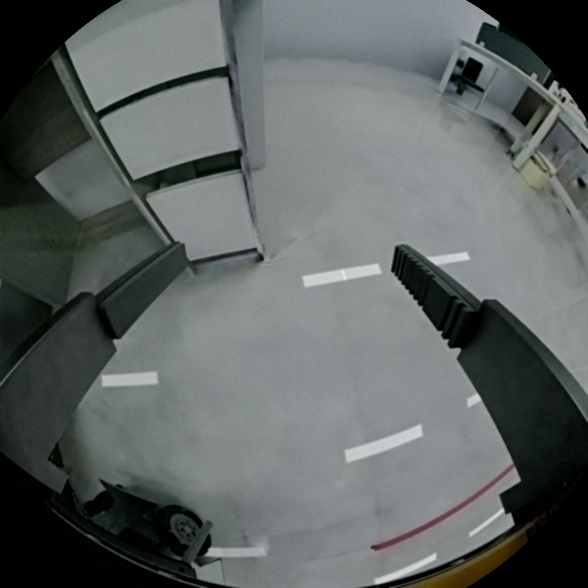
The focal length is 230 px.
Query: Distance of the white desk drawer at pixel x=190, y=51 relative to the spot at x=197, y=155?
Result: Around 181 mm, point to point.
Query: Given the spot at x=209, y=269 and the white desk drawer at pixel x=190, y=51, return the one closer to the camera.
Result: The white desk drawer at pixel x=190, y=51 sits closer.
Query: Need depth of the spot at x=132, y=407 from the camera.
Result: Looks like 534 mm.
Query: what is distance between the spot at x=132, y=407 and the spot at x=335, y=115
Result: roughly 1639 mm
Query: Find the depth of the spot at x=335, y=115.
Result: The depth is 1062 mm.
Query: What depth would a depth sensor at the camera report for the spot at x=197, y=155?
Result: The spot at x=197, y=155 sits about 319 mm away.
Query: Range to the spot at x=418, y=488?
Result: Depth: 470 mm.
